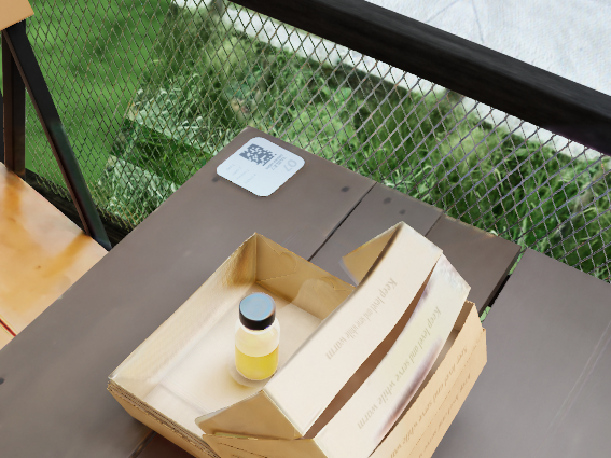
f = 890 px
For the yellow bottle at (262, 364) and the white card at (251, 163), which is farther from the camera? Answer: the white card
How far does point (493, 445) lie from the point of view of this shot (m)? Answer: roughly 0.754 metres
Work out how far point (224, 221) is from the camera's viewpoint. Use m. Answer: roughly 0.931 metres
